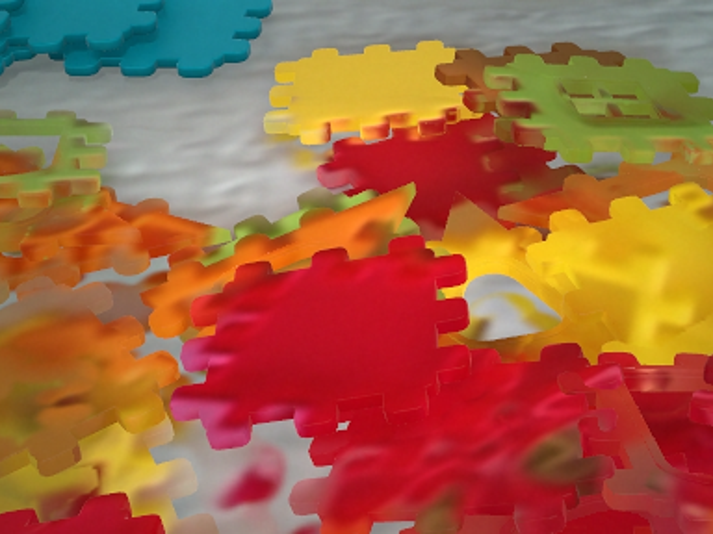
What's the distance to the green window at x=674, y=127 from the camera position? approx. 329 millimeters
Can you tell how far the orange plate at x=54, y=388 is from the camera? approx. 269 millimeters
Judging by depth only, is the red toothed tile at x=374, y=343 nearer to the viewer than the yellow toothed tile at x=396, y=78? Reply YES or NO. YES
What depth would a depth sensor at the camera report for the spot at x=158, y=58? approx. 390 millimeters
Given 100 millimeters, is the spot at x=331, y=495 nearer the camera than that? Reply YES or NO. NO
